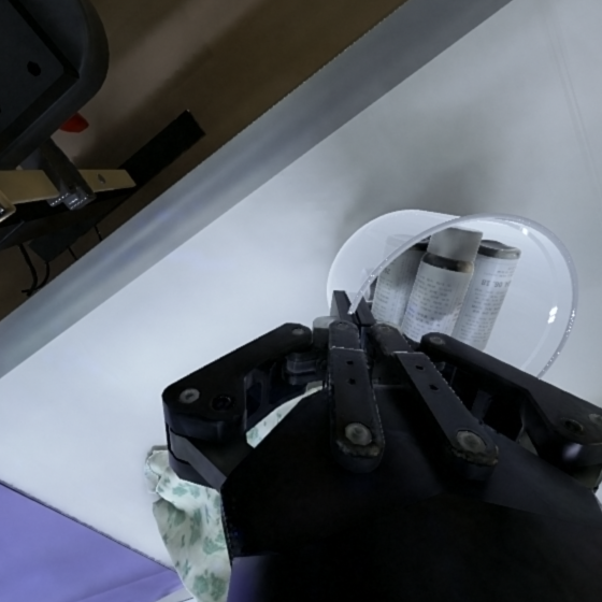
how far pixel (325, 295) from the clear round container seen at (544, 280)
Answer:
13.4cm
I want to know how far the clear round container seen at (544, 280) is from the camera.
Answer:
16.1cm
I want to know how far pixel (325, 295) is from the camera.
Answer:
24.6cm
Along the camera's depth axis, how much farther is pixel (155, 591) than pixel (8, 555)?
Answer:
5.5cm
How far into the scene is pixel (426, 54), counting from the camera?
Answer:
18.4cm
Calculate the distance from pixel (426, 54) to pixel (130, 466).
Answer:
40.9cm
